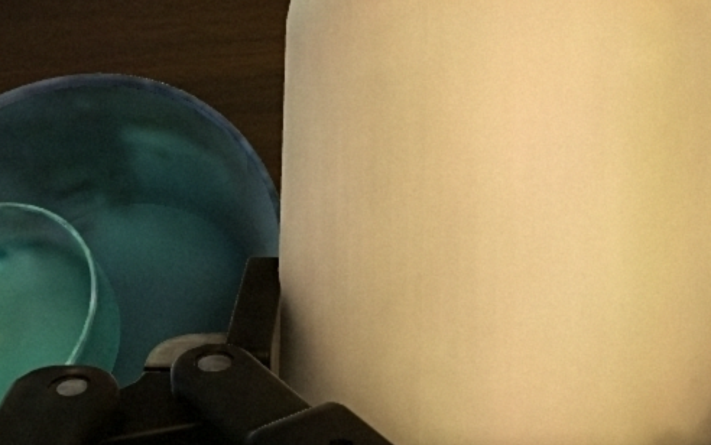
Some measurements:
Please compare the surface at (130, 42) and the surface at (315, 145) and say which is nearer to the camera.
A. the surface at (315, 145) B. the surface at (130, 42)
A. the surface at (315, 145)

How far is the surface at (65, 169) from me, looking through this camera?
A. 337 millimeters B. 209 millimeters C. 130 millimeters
A. 337 millimeters

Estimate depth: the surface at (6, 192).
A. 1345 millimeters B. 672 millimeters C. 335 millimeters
C. 335 millimeters

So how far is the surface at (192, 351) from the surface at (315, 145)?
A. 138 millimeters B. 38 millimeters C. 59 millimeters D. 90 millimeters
B. 38 millimeters

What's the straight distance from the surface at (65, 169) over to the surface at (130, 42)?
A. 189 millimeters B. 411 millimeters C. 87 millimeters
C. 87 millimeters

